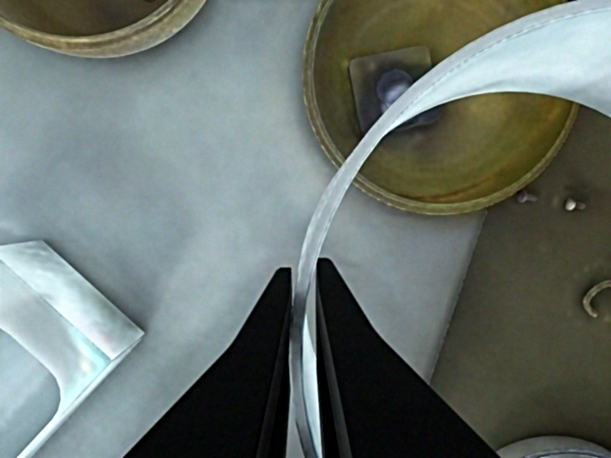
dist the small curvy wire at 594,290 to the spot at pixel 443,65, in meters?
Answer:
The spot at pixel 443,65 lies at a distance from the small curvy wire at 594,290 of about 0.228 m.
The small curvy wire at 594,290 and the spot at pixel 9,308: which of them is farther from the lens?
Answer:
In this photo, of the small curvy wire at 594,290 and the spot at pixel 9,308, the more distant one is the small curvy wire at 594,290.
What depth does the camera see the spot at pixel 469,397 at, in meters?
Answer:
The camera is separated from the spot at pixel 469,397 by 0.266 m.
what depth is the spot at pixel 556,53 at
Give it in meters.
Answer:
The camera sees the spot at pixel 556,53 at a depth of 0.112 m.
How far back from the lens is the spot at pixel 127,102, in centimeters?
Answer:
The depth of the spot at pixel 127,102 is 25.2 cm.
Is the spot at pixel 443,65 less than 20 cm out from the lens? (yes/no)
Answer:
Yes
